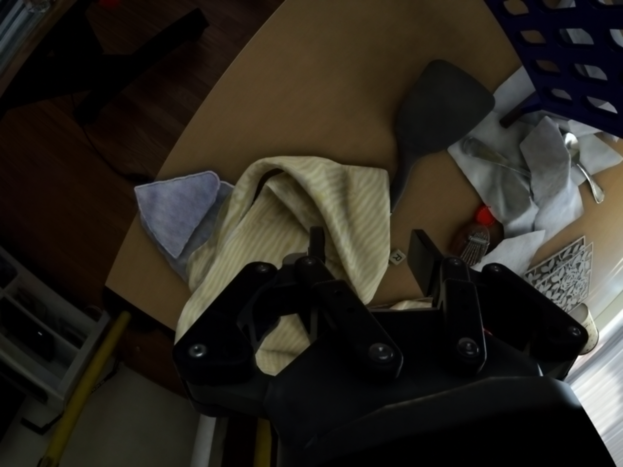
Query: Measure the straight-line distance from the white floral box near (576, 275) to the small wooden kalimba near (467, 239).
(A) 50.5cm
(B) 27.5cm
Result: (B) 27.5cm
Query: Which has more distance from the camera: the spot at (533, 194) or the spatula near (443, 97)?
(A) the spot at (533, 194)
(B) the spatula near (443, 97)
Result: (A) the spot at (533, 194)
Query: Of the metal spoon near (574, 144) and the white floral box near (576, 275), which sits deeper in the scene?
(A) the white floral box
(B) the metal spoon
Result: (A) the white floral box
